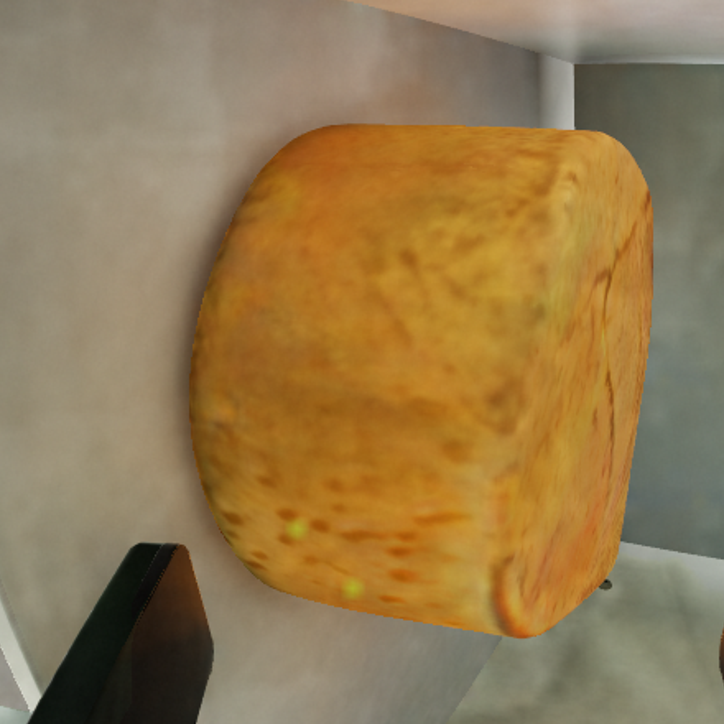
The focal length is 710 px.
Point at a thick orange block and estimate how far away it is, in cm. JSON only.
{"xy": [344, 343], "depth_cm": 10.4}
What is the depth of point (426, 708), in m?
0.22
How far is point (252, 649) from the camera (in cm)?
13.6
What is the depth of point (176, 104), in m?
0.10
